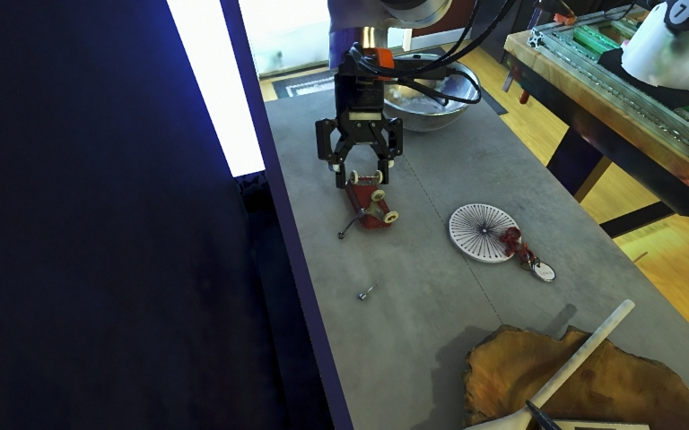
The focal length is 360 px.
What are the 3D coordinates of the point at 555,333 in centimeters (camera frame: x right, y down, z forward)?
(26.2, 14.8, 44.1)

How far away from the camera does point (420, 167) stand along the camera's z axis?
0.624 m

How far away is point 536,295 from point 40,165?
524mm

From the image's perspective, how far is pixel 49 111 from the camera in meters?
0.224

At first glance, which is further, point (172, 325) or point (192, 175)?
point (192, 175)

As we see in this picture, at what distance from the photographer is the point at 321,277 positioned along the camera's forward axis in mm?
497

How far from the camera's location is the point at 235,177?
1.358 meters

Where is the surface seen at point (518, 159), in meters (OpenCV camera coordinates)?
(0.309, -0.098, 0.628)

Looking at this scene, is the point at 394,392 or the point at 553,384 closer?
the point at 553,384

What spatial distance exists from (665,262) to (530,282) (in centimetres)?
128.5

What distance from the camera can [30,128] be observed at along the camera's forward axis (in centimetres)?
19.9

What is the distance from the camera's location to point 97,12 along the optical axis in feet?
1.171

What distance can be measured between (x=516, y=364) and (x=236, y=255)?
65.6 centimetres

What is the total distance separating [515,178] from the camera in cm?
60.1

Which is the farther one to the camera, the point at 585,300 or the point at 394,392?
the point at 585,300

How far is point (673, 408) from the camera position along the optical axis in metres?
0.350

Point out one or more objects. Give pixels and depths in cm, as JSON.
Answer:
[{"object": "pen", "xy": [537, 412], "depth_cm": 33.1}, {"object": "red toy trailer", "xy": [379, 216], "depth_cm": 52.3}, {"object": "red trinket", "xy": [527, 263], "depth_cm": 49.7}, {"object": "white coaster", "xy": [478, 231], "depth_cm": 52.7}, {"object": "wooden spoon", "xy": [557, 377], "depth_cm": 35.2}]

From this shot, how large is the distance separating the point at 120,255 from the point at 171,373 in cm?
11.1
